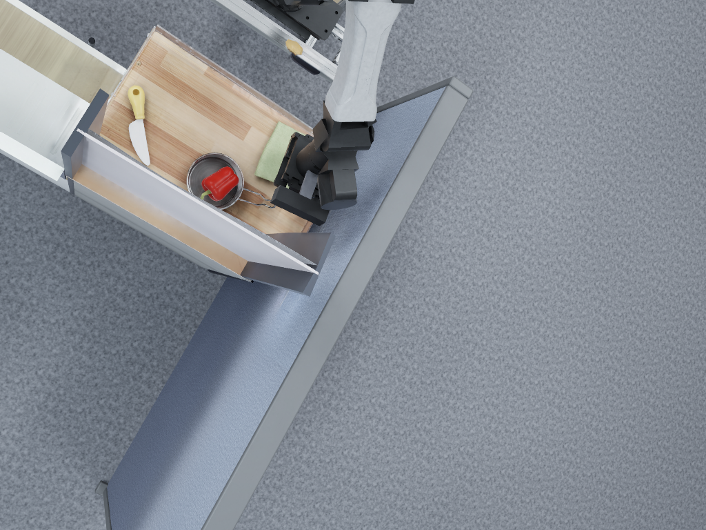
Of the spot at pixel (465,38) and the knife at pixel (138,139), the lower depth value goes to the knife at pixel (138,139).
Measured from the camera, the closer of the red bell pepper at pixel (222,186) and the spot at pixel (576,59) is the red bell pepper at pixel (222,186).
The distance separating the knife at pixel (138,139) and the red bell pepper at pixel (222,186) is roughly 0.16 m.
